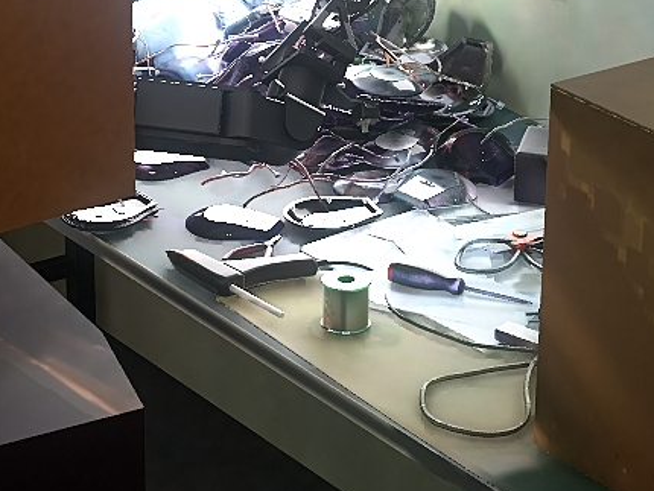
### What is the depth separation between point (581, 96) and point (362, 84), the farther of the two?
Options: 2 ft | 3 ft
3 ft

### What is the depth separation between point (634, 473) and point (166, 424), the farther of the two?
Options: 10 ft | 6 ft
6 ft

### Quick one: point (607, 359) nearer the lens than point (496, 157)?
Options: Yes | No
Yes

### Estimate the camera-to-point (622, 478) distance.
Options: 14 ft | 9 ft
9 ft

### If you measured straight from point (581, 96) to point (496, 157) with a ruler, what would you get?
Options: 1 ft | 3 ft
3 ft

